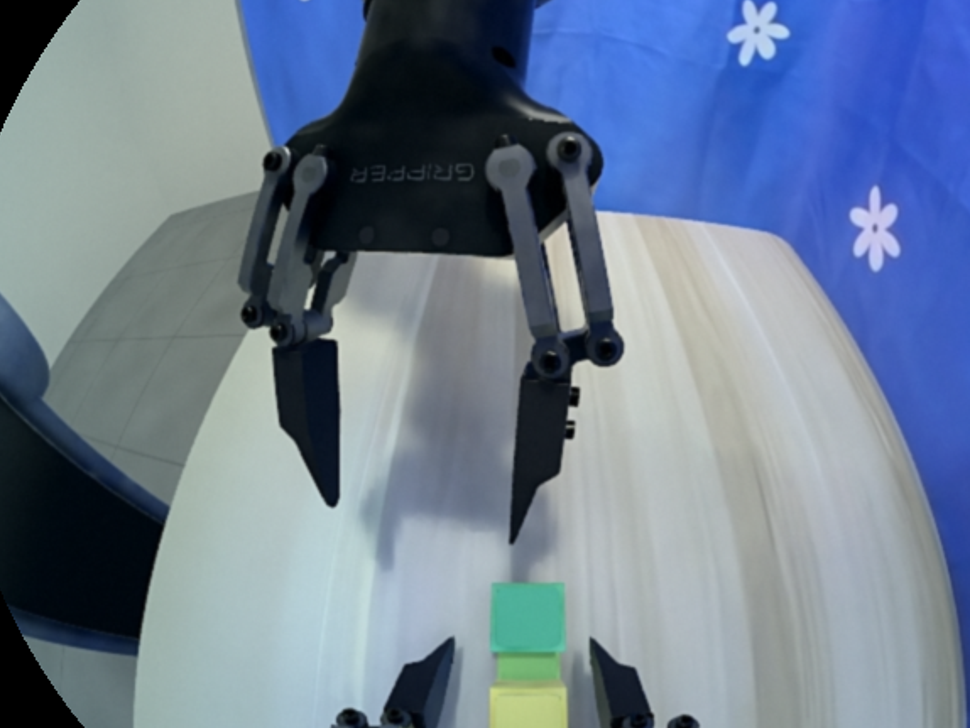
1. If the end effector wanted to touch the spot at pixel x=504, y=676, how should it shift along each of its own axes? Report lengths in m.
Measured from the fingertips in the gripper frame, the spot at pixel x=504, y=676 lies 0.009 metres to the left, 0.032 metres down and 0.011 metres forward.
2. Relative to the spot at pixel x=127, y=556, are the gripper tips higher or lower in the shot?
The gripper tips are lower in the shot.
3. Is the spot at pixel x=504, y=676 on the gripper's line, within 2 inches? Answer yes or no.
yes
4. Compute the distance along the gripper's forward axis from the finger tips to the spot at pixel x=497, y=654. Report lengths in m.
0.021 metres along the approach axis.
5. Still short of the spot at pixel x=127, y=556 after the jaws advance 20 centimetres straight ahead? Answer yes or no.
no
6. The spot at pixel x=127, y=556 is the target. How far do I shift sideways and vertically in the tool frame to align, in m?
It's 0.420 metres to the left and 0.077 metres down in the gripper's frame.
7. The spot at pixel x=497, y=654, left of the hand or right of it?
Confirmed: left.
